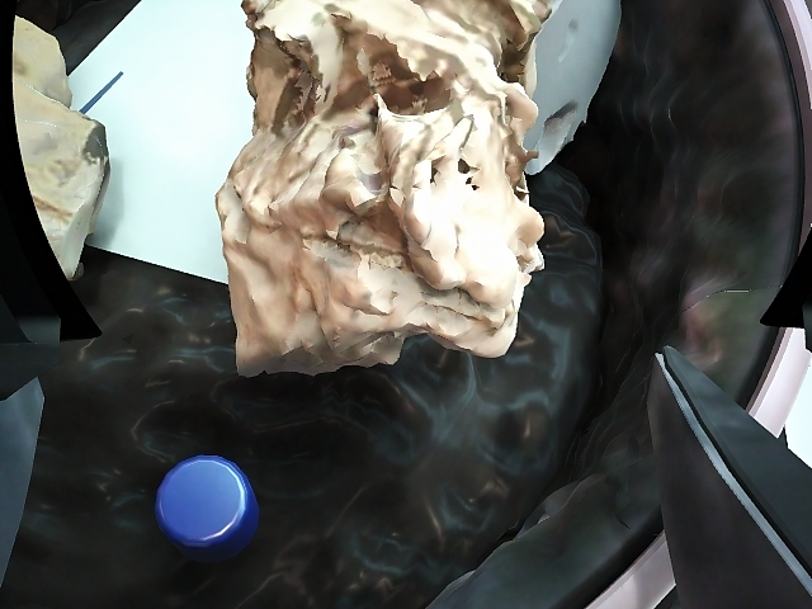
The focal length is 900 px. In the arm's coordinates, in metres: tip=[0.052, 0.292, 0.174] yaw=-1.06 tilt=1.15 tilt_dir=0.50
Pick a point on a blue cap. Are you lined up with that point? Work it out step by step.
Blue cap: at (203, 491)
Spot straight below the gripper: (361, 528)
Gap right in the image: about -0.028 m
Gap up in the image: about -0.001 m
Image right, in the arm's axes = (cos(yaw), sin(yaw)) = (cos(-1.06), sin(-1.06)) = (0.489, -0.872)
Image up, in the arm's axes = (-sin(yaw), cos(yaw)) = (0.872, 0.489)
Move = gap right * image right + gap up * image up = -0.028 * (0.489, -0.872) + (-0.001) * (0.872, 0.489) = (-0.015, 0.024) m
Goal = tip + move = (0.052, 0.292) + (-0.015, 0.024) = (0.037, 0.316) m
Length of the move = sqrt((-0.015)^2 + 0.024^2) = 0.028 m
Lined up (within 0.02 m)? 0.028 >= 0.02, so no
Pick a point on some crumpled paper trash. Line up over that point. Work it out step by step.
Crumpled paper trash: at (327, 281)
Spot straight below the gripper: (361, 528)
Gap right in the image: about -0.004 m
Gap up in the image: about 0.020 m
Image right, in the arm's axes = (cos(yaw), sin(yaw)) = (cos(-1.06), sin(-1.06)) = (0.489, -0.872)
Image up, in the arm's axes = (-sin(yaw), cos(yaw)) = (0.872, 0.489)
Move = gap right * image right + gap up * image up = -0.004 * (0.489, -0.872) + 0.020 * (0.872, 0.489) = (0.015, 0.013) m
Goal = tip + move = (0.052, 0.292) + (0.015, 0.013) = (0.067, 0.305) m
Length of the move = sqrt(0.015^2 + 0.013^2) = 0.01985 m
Already lined up (within 0.02 m)? 0.01985 < 0.02, so yes
